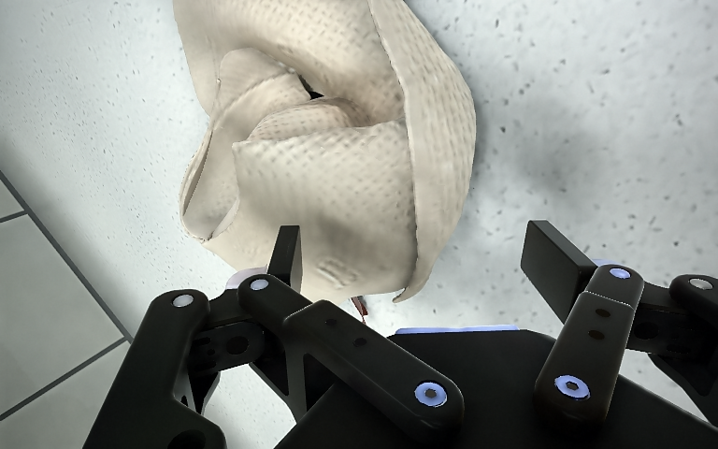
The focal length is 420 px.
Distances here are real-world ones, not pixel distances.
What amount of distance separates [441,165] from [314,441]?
11.5 cm

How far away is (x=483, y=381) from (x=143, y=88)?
32.2cm

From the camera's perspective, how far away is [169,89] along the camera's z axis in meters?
0.298

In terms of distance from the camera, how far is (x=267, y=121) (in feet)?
0.643

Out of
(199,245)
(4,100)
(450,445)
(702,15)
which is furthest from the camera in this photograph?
(4,100)

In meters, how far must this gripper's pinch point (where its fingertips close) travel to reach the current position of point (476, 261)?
0.066

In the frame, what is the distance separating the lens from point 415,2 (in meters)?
0.186

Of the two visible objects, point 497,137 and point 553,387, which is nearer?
point 553,387

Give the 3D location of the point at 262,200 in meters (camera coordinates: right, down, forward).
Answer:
(-0.042, -0.010, 0.185)

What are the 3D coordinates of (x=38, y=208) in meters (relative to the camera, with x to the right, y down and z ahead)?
(-0.391, -0.020, 0.517)

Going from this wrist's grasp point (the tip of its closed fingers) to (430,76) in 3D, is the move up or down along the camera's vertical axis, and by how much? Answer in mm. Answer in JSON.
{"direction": "up", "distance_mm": 57}

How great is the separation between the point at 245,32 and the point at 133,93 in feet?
0.552

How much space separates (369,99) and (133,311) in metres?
0.425

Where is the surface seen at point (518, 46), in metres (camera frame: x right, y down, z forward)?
(0.064, -0.072, 0.171)

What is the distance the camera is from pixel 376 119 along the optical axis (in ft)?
0.652

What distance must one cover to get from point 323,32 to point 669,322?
0.162 meters

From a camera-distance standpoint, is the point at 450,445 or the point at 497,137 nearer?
the point at 450,445

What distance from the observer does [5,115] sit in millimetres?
463

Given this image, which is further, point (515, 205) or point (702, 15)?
point (515, 205)

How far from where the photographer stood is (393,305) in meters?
0.265

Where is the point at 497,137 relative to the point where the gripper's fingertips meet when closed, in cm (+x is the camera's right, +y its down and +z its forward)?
(4.2, -4.2, 1.7)

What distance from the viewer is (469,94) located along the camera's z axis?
0.579ft

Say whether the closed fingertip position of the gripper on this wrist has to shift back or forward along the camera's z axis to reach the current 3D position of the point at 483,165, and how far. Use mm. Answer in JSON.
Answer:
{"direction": "forward", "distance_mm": 26}

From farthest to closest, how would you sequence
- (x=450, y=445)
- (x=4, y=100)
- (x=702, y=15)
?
(x=4, y=100), (x=702, y=15), (x=450, y=445)

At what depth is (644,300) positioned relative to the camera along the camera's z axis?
115mm

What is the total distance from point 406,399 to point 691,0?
159mm

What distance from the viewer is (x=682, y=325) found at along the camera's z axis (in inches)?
4.43
